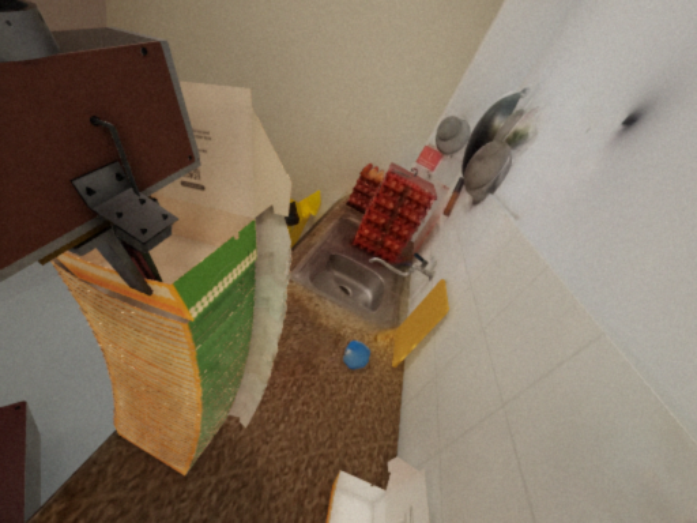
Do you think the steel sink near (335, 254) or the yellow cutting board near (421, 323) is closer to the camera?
yellow cutting board
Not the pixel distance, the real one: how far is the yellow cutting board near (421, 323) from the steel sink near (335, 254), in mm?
635
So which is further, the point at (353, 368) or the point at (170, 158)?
point at (353, 368)
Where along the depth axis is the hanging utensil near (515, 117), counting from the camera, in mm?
1030
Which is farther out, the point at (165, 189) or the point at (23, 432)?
point at (23, 432)
